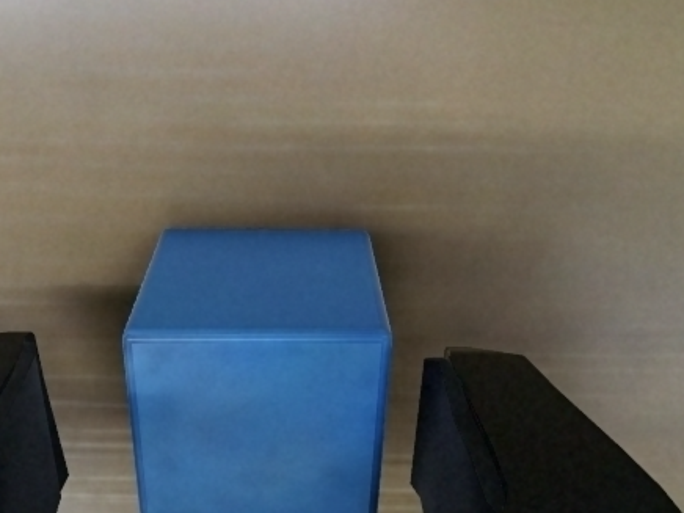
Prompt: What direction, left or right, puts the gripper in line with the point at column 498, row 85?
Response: right

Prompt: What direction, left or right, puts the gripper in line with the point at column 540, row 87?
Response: right

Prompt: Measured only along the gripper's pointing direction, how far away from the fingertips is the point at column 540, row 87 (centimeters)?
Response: approximately 0.9 centimeters

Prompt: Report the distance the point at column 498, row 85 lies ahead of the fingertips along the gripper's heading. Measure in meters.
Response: approximately 0.010 meters

